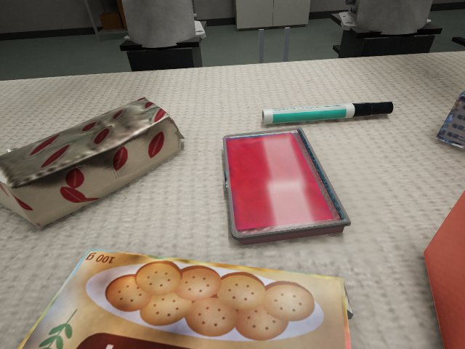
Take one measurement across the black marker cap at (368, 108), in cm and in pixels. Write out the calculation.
Real size ≈ 4.5 cm
Edges: (354, 110), (393, 107)
Apparent size = √((393 − 354)² + (110 − 107)²) = 39 px
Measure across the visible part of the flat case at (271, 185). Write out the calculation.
Real size ≈ 8.0 cm
Edges: (227, 191), (328, 178)
Apparent size = √((328 − 227)² + (191 − 178)²) = 102 px
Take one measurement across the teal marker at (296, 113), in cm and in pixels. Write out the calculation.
Real size ≈ 10.3 cm
Edges: (262, 116), (354, 110)
Apparent size = √((354 − 262)² + (116 − 110)²) = 92 px
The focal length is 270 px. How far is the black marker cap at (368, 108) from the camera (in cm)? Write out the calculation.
Depth = focal length × real size / apparent size = 270 × 4.5 / 39 = 31.2 cm
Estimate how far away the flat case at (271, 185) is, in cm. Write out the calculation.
Depth = focal length × real size / apparent size = 270 × 8.0 / 102 = 21.2 cm
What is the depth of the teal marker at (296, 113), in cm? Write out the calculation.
Depth = focal length × real size / apparent size = 270 × 10.3 / 92 = 30.2 cm
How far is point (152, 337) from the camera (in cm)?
12.5
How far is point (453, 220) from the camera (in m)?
0.146
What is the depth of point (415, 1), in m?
0.524
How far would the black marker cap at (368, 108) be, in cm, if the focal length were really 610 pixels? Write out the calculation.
Depth = focal length × real size / apparent size = 610 × 4.5 / 39 = 70.4 cm
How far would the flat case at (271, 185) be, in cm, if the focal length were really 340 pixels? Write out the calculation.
Depth = focal length × real size / apparent size = 340 × 8.0 / 102 = 26.7 cm
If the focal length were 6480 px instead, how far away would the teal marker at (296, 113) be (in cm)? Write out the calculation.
Depth = focal length × real size / apparent size = 6480 × 10.3 / 92 = 725.5 cm
